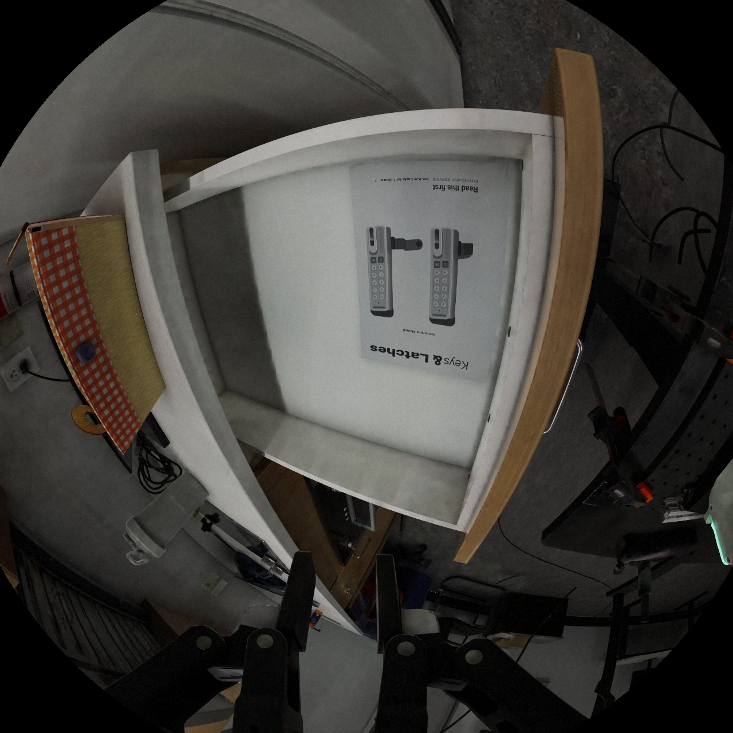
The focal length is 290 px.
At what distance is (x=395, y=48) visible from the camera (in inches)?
6.93

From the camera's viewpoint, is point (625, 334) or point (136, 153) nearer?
point (136, 153)

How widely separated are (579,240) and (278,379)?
1.414 ft

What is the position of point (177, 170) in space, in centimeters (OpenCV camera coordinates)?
(-20.4, -21.2, 21.1)

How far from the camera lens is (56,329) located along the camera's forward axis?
0.14m

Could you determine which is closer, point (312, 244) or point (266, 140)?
point (312, 244)

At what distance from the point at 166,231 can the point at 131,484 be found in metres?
0.93

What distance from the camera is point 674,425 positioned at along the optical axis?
0.17 metres

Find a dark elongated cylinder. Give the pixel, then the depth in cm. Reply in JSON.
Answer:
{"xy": [626, 551], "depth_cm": 23.8}

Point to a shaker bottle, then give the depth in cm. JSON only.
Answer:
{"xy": [154, 519], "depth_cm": 40.1}

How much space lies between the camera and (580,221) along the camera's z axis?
0.09 meters

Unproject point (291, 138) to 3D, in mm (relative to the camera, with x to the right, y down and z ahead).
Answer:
(-53, -159, 152)

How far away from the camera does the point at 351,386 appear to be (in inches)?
14.96

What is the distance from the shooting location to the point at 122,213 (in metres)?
0.18

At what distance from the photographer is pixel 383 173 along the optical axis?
221 millimetres

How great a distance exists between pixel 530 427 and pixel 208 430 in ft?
1.06

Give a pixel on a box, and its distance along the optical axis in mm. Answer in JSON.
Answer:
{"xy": [98, 334], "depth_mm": 186}

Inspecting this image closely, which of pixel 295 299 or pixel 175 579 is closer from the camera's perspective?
pixel 295 299

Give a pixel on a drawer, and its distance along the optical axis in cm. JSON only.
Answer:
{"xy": [438, 434], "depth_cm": 35.7}

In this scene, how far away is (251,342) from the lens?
0.43m

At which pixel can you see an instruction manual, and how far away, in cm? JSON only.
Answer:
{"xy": [403, 276], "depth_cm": 26.9}

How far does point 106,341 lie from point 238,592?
1.77m
